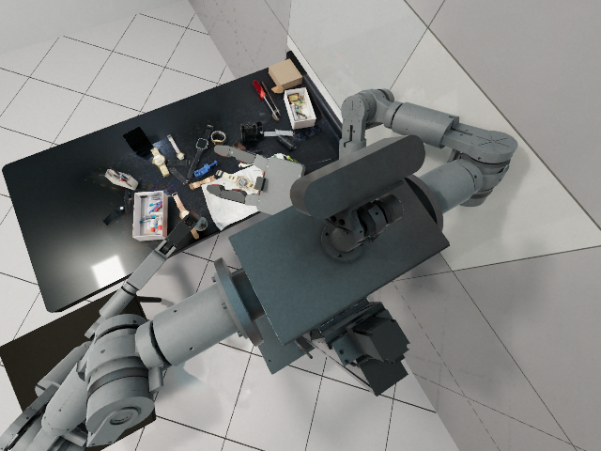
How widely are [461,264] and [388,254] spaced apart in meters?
0.641

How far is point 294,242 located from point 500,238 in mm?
647

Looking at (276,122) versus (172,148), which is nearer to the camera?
(172,148)

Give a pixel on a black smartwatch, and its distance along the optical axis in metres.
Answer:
(203, 141), 1.077 metres

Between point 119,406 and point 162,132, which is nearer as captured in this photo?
point 119,406

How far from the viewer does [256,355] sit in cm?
162.6

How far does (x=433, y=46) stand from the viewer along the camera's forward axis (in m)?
0.683

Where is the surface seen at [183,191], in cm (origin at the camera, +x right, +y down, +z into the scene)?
(-46.3, -13.4, 102.0)

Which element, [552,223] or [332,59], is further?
[332,59]

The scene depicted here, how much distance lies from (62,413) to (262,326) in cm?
89.9

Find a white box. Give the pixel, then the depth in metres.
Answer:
(296, 124), 1.145 metres

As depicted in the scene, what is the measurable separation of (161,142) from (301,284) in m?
0.975

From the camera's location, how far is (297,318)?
1.290ft

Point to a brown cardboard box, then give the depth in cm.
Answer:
(282, 69), 120.7 cm

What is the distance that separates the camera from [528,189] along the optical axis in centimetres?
65.3

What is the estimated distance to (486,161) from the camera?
575 mm

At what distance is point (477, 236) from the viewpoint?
0.833 m

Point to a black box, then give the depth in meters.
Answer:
(141, 144), 0.998 meters

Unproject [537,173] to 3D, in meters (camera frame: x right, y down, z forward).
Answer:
(0.506, -0.112, 0.621)

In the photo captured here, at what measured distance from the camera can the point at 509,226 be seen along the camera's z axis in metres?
0.734

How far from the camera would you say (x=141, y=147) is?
39.91 inches
